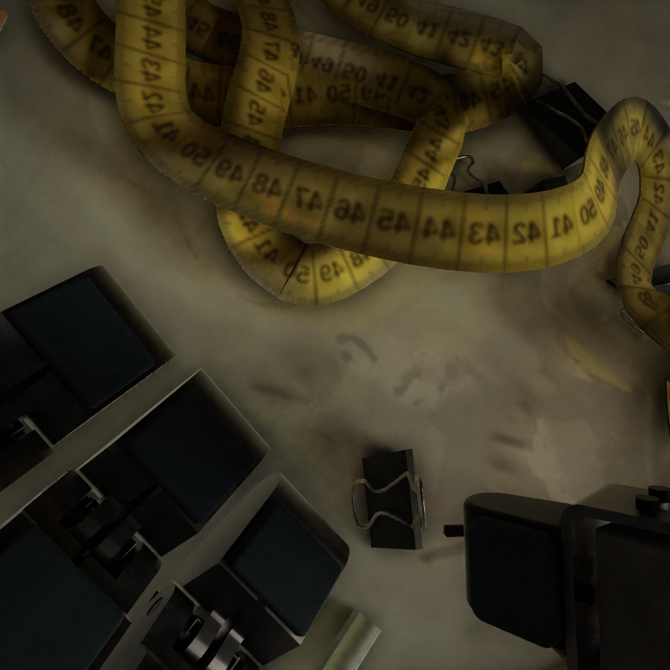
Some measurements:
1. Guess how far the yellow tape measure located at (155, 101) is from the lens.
11.9 centimeters
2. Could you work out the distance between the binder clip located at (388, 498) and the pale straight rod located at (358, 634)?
3.6 centimeters
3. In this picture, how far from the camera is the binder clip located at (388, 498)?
13.7 centimeters
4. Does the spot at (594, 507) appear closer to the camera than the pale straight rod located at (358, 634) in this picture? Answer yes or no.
yes
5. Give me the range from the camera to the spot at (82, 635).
7.4 centimeters
